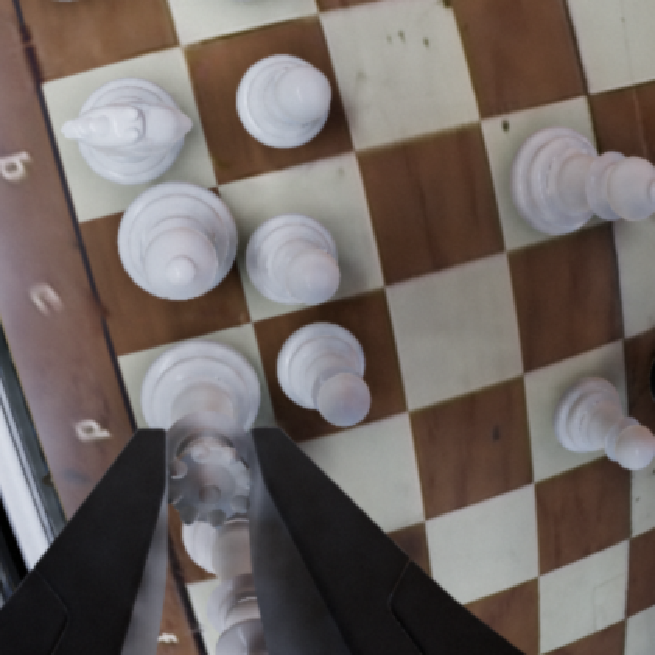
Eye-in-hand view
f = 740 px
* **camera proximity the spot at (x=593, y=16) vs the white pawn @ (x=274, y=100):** the white pawn @ (x=274, y=100)
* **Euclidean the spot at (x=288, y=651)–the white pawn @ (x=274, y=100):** 8 cm
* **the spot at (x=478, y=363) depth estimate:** 15 cm
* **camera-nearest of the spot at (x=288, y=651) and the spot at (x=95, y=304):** the spot at (x=288, y=651)
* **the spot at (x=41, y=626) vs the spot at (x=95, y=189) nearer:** the spot at (x=41, y=626)
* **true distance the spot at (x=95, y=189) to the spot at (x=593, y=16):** 10 cm
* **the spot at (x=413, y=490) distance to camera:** 15 cm
